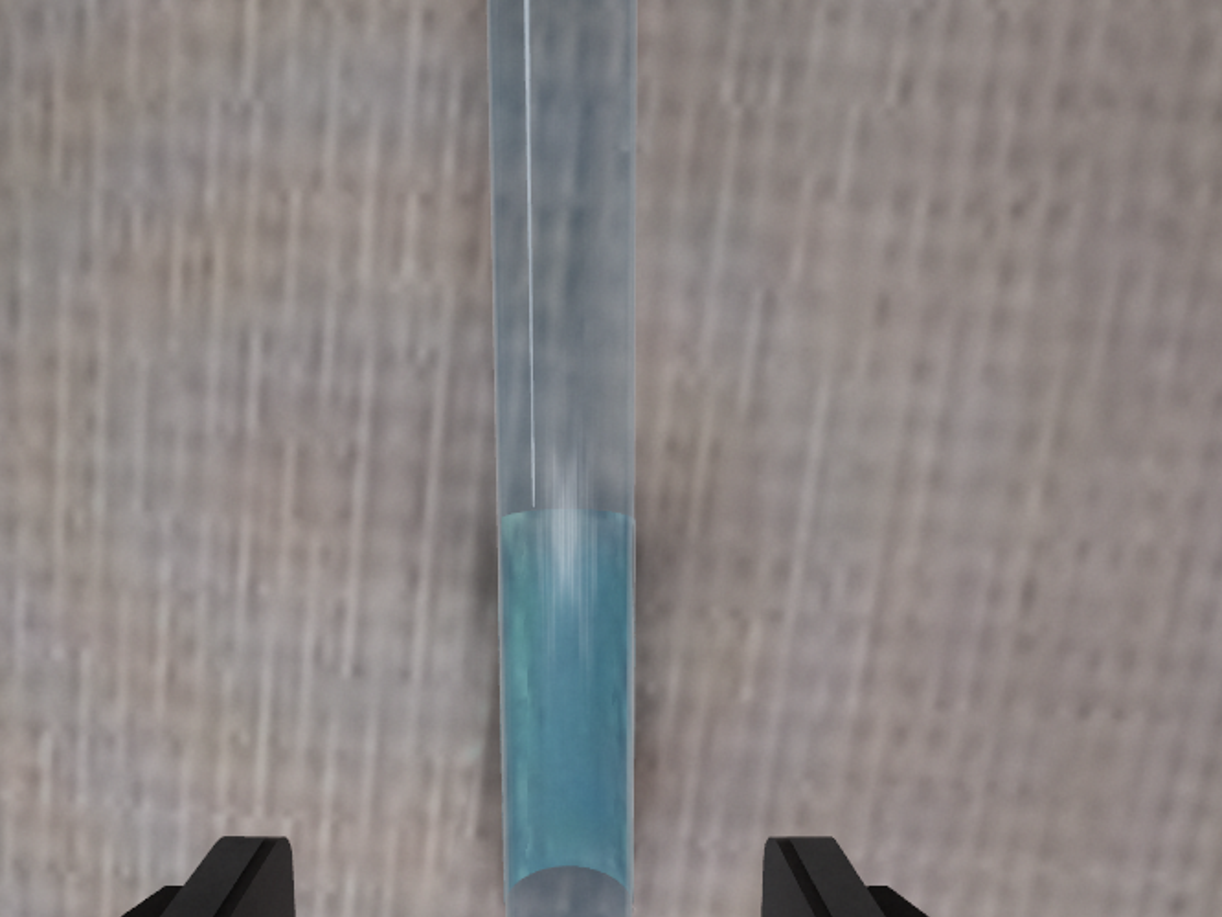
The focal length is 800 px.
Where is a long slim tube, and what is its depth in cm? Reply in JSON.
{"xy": [577, 120], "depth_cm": 13.6}
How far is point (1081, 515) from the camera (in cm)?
17.7
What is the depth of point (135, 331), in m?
0.17
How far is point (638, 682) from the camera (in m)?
0.18
